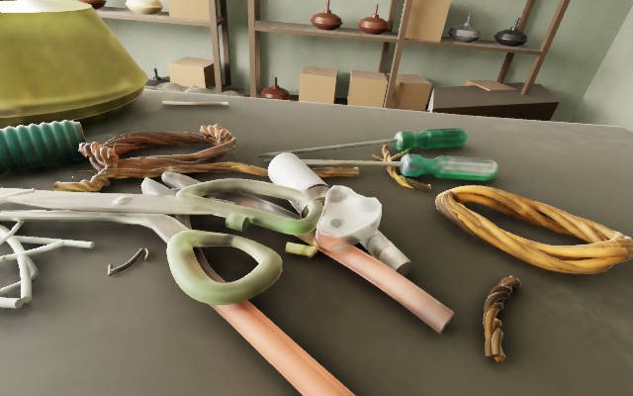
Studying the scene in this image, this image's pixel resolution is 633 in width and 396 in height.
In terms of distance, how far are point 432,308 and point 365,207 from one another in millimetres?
68

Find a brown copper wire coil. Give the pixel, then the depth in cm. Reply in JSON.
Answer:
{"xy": [101, 158], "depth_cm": 23.7}

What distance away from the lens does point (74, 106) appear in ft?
0.927

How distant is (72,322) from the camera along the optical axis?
150mm

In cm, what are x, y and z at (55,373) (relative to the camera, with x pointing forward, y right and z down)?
(13.1, -10.5, 7.1)

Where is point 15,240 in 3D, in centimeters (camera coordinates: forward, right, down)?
(18.0, -16.7, 2.3)

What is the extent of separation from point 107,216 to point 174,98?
26.5 cm

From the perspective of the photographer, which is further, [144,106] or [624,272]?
[144,106]

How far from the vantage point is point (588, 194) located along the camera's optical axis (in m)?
0.293

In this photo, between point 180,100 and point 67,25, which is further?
point 180,100

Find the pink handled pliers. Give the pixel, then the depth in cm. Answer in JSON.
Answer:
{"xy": [303, 379], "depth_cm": 12.5}

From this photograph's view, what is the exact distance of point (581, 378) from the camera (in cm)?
14.8

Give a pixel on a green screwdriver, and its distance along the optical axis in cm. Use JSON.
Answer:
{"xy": [434, 139], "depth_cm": 33.5}

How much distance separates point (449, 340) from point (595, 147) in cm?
38.5

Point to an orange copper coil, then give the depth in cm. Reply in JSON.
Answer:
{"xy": [524, 210], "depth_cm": 24.1}

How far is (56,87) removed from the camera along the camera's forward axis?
275 millimetres

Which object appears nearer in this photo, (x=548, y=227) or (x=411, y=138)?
(x=548, y=227)

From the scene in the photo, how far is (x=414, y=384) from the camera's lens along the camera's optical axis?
0.139 m

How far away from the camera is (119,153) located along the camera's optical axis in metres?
0.275

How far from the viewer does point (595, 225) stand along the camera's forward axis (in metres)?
0.224

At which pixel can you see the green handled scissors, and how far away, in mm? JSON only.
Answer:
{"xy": [142, 211], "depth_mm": 193}

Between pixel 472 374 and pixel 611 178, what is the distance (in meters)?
0.304
